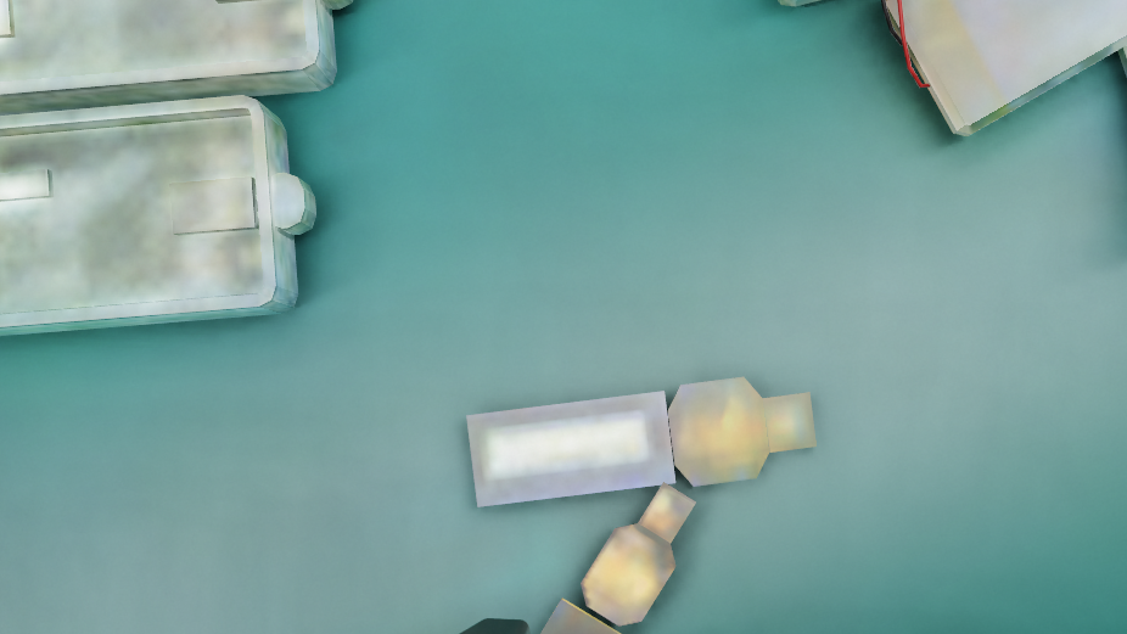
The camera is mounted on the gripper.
Q1. I need the width of the small flat display at (701, 432).
A1. That'd be about 1.2 cm.

Q2. How long is the small flat display at (701, 432), measured along its longest visible side?
A2. around 4.4 cm

Q3. The small flat display at (701, 432) is how far from the camera?
A3. Roughly 15.4 cm.

